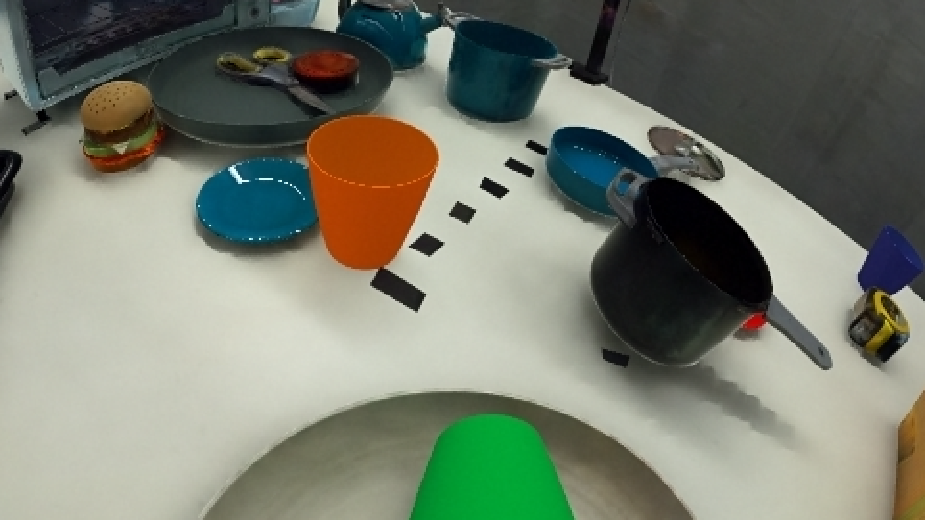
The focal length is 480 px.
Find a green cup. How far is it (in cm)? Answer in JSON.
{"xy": [473, 497], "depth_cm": 15.9}
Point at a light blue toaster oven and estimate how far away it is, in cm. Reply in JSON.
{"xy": [121, 0], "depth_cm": 35.4}
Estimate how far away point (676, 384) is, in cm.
29.6
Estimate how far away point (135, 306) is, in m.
0.264
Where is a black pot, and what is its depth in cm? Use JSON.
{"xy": [711, 284], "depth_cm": 23.1}
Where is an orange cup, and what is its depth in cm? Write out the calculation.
Position in the image: (371, 167)
Opposite edges: (332, 255), (387, 117)
Size in the image = √((387 - 332)² + (255 - 117)²) = 149 px
Physical size ≈ 9.7 cm
Depth = focal length × physical size / size in the image = 480 × 9.7 / 149 = 31.2 cm
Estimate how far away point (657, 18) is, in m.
0.754
